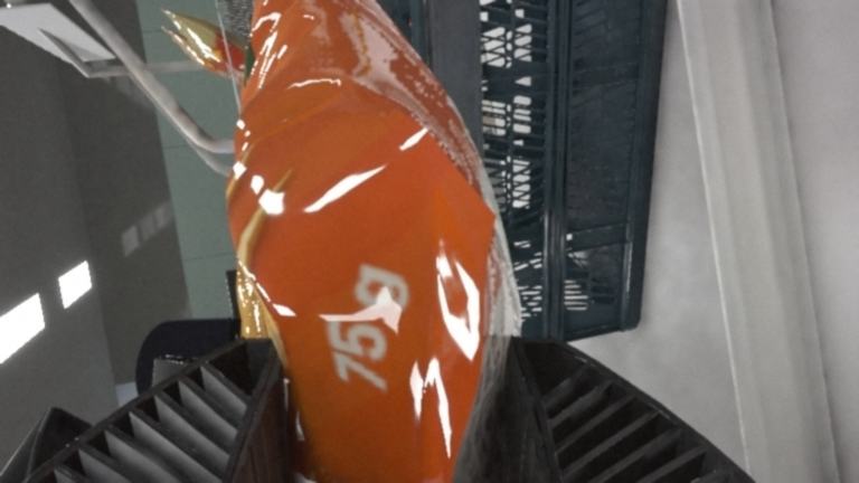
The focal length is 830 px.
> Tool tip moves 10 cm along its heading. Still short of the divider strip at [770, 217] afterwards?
Yes.
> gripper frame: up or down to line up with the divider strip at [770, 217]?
Down.
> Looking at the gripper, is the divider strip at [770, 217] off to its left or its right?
Right.
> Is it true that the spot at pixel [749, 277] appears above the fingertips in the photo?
Yes.
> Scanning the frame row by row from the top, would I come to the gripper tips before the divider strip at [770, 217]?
No.
